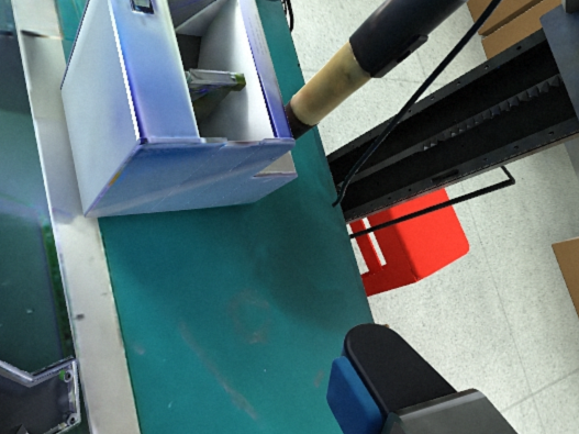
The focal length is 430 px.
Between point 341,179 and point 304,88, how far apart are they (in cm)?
52.4

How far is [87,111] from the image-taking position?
1.018 feet

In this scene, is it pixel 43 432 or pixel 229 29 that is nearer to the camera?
pixel 43 432

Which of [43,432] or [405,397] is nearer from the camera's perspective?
[405,397]

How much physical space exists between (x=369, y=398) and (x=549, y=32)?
627 mm

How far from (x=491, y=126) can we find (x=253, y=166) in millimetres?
501

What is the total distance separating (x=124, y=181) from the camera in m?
0.290

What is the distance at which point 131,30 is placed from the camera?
0.851ft

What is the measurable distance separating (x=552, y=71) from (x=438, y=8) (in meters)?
0.409

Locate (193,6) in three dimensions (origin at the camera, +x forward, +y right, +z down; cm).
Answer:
(32.9, -7.7, -16.0)

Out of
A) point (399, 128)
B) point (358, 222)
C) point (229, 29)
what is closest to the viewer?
point (229, 29)

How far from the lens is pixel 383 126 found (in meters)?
0.812

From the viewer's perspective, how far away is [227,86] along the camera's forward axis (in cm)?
32.0

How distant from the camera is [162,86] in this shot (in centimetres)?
26.1

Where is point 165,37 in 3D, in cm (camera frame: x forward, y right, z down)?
(27.4, -8.3, -11.6)

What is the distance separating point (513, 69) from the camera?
0.703 m

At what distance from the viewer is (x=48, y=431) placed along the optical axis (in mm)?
267
